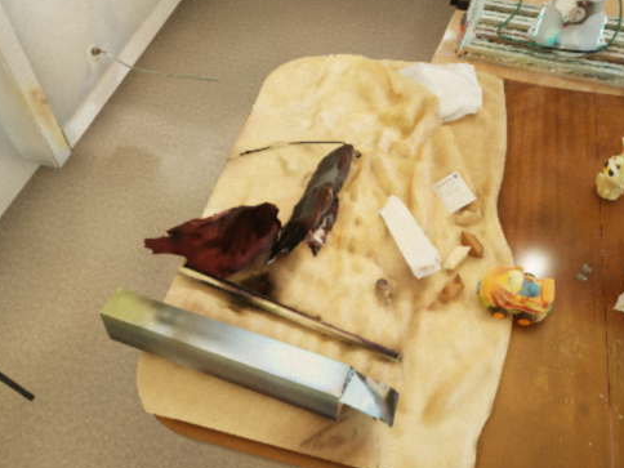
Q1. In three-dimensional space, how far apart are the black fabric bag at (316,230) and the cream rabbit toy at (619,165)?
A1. about 0.593 metres

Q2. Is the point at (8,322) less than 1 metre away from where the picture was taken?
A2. no

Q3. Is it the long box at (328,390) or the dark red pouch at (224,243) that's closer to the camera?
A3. the long box

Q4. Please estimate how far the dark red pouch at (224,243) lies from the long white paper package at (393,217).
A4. about 0.329 metres

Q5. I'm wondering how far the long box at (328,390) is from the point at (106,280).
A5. about 1.341 metres

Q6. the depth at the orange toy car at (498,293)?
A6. about 1.042 metres

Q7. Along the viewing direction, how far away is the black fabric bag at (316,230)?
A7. about 1.163 metres

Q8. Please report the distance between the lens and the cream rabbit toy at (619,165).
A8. about 1.166 metres

